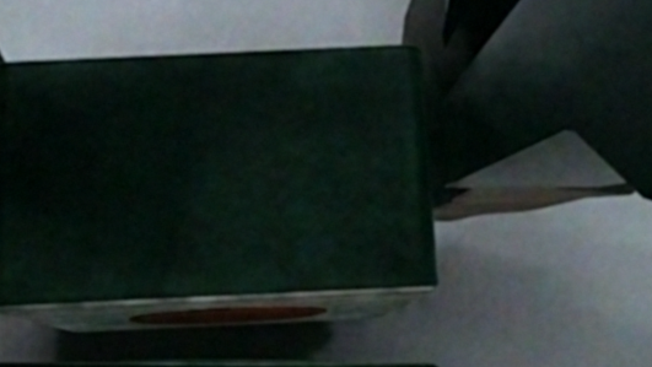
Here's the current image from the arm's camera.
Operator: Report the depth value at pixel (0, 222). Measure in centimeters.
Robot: ~7.6 cm
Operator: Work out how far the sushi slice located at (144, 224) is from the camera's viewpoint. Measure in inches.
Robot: ~3.0 in
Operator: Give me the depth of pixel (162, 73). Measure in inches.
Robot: ~3.1 in
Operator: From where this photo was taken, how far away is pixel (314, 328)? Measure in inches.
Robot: ~4.8 in
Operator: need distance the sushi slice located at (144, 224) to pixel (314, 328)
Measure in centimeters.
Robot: ~5.0 cm
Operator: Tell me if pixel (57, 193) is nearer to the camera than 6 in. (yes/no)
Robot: yes
